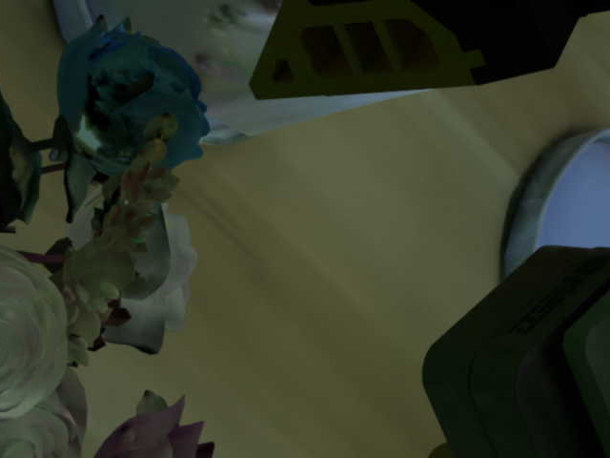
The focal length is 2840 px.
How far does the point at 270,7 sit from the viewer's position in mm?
766

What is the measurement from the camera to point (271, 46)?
0.551 metres

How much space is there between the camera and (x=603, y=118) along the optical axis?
1.014 m

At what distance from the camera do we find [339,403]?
0.896 meters

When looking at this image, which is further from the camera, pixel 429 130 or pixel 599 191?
pixel 599 191

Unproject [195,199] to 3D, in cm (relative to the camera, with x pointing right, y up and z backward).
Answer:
(-3.3, 0.9, -84.7)

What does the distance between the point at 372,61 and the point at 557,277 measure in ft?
0.242

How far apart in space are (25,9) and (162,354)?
0.112 metres

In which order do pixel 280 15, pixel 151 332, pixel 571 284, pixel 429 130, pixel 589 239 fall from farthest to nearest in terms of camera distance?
pixel 589 239, pixel 429 130, pixel 151 332, pixel 280 15, pixel 571 284

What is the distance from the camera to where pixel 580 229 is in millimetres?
996

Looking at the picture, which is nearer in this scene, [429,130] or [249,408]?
[249,408]

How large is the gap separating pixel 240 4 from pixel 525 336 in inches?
12.30

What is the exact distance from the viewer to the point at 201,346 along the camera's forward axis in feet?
2.779

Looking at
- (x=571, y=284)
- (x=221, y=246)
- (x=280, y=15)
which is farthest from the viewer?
(x=221, y=246)

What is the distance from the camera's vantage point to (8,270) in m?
0.568

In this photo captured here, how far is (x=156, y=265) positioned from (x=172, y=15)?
0.157 meters

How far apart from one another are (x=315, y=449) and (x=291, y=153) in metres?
0.093

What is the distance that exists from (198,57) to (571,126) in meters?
0.244

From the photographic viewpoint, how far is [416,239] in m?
0.928

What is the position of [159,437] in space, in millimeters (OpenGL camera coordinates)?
(-31, -44, -608)

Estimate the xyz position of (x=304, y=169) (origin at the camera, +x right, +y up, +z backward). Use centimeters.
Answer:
(0.0, 1.9, -88.6)

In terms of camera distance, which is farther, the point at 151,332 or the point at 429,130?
the point at 429,130

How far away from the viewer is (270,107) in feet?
2.635
